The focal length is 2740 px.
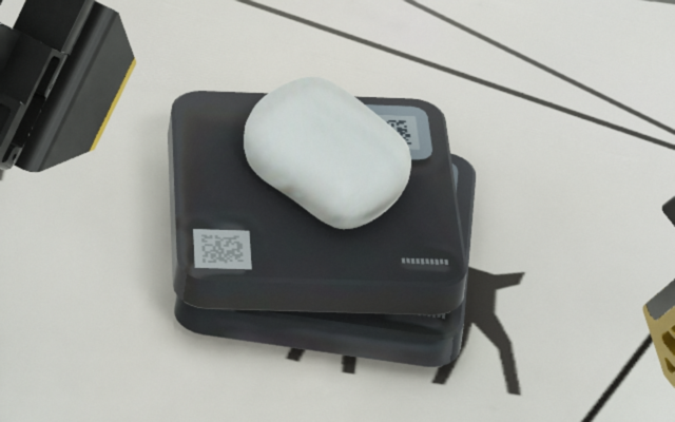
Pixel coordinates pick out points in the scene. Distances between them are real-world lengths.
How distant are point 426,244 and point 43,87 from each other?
8.50 inches

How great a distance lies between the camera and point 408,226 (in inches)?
41.81

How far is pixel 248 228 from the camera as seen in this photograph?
3.450ft

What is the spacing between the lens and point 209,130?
109.0cm

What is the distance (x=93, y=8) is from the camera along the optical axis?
899 mm

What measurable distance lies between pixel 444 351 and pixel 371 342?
28 millimetres

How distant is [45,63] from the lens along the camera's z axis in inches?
34.79

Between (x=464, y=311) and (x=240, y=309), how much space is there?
0.089 metres

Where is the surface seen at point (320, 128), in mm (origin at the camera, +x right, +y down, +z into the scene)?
(-7, -32, 1064)

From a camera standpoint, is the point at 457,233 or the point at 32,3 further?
the point at 457,233

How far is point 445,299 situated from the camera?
1046 millimetres

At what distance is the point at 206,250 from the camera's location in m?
1.040

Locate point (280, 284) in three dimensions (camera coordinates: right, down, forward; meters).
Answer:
(-0.022, 0.028, 1.034)

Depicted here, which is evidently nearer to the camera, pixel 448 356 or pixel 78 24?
pixel 78 24

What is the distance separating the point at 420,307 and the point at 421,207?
4.5 centimetres

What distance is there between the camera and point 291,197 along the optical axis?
1.059m

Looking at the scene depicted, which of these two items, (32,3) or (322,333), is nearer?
(32,3)

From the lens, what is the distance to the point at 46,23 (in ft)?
2.928

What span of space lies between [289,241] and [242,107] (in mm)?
78

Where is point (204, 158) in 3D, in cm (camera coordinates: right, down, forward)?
(-5.2, -2.1, 107.7)
